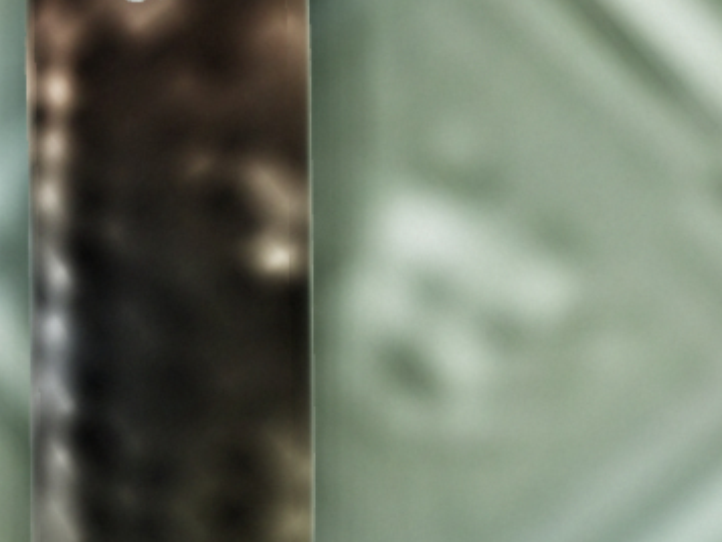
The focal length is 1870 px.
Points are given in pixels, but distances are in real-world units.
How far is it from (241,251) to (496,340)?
0.93 inches

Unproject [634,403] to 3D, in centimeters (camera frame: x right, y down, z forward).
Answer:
(1.8, 0.9, 12.7)

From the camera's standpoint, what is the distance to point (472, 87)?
12.4 cm

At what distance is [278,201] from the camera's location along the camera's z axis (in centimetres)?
11.2

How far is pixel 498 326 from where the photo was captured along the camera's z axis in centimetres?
12.6

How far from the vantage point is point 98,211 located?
0.110 meters

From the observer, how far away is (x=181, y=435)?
11.0cm

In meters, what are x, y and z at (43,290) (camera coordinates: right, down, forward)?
(-0.019, 0.001, 0.113)

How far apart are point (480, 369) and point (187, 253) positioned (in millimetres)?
26

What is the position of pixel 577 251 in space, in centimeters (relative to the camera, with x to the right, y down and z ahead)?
(1.4, -0.1, 12.6)

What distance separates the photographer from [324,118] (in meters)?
0.124

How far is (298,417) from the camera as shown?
113 mm

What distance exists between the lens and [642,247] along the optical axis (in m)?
0.126

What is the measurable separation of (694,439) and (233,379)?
35 millimetres

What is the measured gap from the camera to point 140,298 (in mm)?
110
